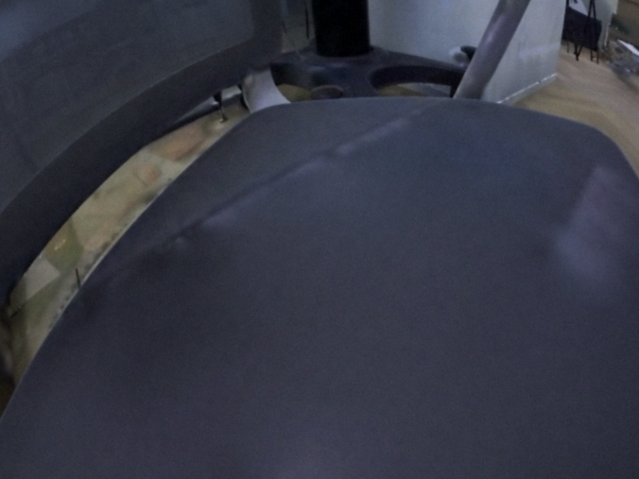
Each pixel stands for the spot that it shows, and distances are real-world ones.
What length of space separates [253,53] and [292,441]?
30.4 centimetres

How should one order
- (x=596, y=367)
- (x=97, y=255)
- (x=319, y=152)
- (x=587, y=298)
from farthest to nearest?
(x=97, y=255) > (x=319, y=152) > (x=587, y=298) > (x=596, y=367)

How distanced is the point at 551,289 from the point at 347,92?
2.772 feet

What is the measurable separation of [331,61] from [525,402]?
111.3 centimetres

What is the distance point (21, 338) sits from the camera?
654mm

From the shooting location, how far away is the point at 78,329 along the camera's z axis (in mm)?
126

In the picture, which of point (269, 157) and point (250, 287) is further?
point (269, 157)

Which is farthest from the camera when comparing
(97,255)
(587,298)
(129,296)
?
(97,255)

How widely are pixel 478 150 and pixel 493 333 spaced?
0.130m

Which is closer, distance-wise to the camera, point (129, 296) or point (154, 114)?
point (129, 296)

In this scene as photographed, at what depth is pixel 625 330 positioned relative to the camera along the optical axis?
3.52 inches

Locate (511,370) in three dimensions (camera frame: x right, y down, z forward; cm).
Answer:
(6.8, 4.6, 9.3)

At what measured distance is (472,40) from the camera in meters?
0.995

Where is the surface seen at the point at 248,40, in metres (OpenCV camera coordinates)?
(-0.066, -0.183, 0.251)

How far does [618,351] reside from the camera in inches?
3.33

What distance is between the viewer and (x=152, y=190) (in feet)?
3.470

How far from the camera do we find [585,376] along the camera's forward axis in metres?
0.083

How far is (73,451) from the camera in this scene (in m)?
0.084

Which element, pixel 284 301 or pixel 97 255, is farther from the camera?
pixel 97 255

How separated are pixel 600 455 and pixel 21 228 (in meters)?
0.281

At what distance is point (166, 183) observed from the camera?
1.071m

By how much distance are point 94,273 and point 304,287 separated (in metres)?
0.125

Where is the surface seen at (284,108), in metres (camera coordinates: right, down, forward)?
(-0.031, -0.114, 0.262)
